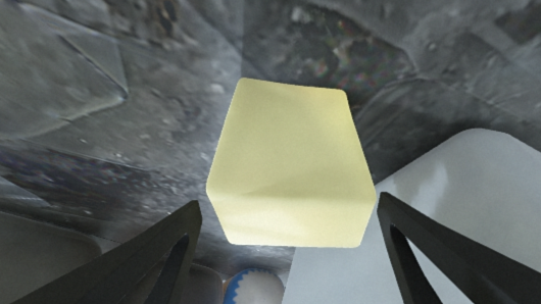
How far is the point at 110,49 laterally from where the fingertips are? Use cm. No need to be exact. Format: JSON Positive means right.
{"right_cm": -11}
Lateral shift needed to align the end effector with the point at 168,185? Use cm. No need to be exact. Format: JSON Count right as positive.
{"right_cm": -14}
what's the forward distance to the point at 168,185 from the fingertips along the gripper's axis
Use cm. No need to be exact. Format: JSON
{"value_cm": 12}
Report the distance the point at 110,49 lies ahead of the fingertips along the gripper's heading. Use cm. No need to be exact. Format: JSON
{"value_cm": 6}
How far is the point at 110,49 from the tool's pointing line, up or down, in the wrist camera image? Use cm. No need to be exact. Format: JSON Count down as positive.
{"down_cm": -7}
